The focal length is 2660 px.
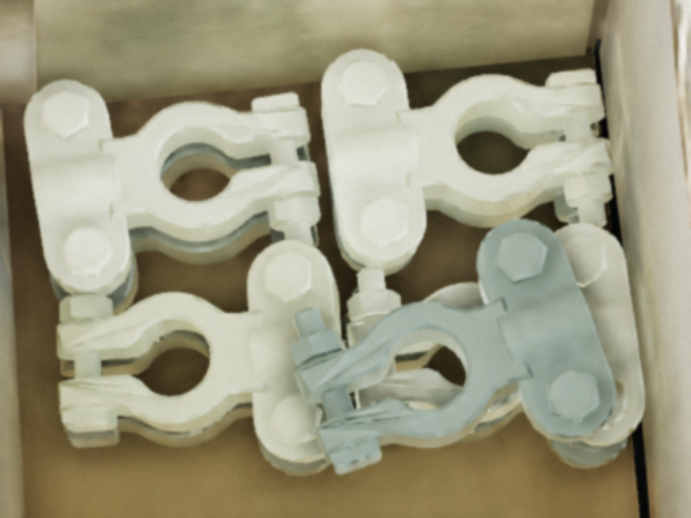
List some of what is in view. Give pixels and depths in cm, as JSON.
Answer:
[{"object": "battery terminal clamp", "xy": [76, 143], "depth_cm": 58.1}]

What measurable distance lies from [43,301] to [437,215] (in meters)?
0.09

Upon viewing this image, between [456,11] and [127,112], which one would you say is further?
[127,112]

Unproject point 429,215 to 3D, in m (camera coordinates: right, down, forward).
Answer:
(0.019, -0.010, 0.607)

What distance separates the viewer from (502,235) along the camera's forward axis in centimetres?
55.5

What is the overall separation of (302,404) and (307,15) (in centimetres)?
8.2

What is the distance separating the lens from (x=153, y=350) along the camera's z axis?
59.4 cm

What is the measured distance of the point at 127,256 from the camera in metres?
0.58

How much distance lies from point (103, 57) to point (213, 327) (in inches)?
2.51

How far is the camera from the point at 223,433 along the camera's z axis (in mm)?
599

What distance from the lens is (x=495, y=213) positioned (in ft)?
1.93

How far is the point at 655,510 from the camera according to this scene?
1.915 feet

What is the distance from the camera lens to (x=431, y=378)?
1.864 ft

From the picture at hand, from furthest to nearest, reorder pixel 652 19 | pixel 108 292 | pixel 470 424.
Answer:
pixel 108 292 > pixel 470 424 > pixel 652 19

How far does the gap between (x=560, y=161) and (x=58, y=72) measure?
11.2 centimetres

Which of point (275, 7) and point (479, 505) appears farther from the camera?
point (479, 505)

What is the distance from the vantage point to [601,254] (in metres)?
0.57

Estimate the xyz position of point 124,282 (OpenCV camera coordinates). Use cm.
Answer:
(-4.9, 0.5, 59.2)
